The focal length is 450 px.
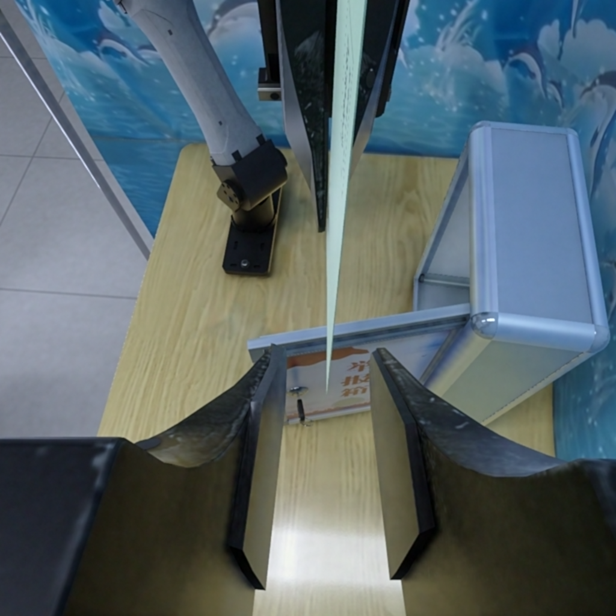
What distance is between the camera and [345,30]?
0.350 ft

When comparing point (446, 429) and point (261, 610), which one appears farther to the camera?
point (261, 610)

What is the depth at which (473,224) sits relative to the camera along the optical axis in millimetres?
364

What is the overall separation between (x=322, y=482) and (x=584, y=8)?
60.7cm

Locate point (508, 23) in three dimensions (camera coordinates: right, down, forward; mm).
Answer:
(258, -365, 576)

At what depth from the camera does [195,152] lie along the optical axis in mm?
787

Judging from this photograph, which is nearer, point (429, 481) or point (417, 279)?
point (429, 481)

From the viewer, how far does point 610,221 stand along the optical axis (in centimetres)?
46.2

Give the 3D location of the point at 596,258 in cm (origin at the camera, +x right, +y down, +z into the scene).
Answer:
(22.0, -3.8, 34.2)

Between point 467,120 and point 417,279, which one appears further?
point 467,120

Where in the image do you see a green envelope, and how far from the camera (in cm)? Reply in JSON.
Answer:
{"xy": [346, 67], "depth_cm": 10.2}

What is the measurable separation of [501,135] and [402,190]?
340 mm

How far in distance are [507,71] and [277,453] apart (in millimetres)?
688

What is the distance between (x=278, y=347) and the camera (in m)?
0.143

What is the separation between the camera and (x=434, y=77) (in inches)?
26.35

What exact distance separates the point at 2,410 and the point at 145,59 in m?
1.179

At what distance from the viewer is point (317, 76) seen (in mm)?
213

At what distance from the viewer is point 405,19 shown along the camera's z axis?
226 millimetres
